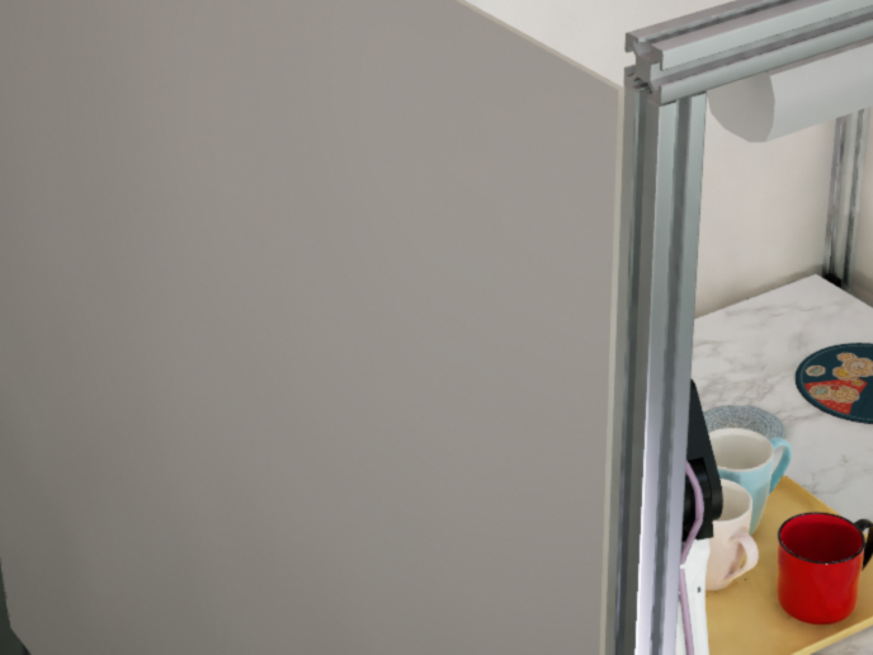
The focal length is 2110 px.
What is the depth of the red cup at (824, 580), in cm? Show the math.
Actual size: about 11.8 cm
Endpoints: (822, 624), (829, 512)
Apparent size = sqrt((829 - 822)^2 + (624 - 512)^2) = 112 px
Depth = focal length * actual size / apparent size = 2110 * 11.8 / 112 = 222.3 cm
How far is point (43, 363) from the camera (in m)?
1.989
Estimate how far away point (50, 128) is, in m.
1.787
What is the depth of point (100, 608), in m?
2.061
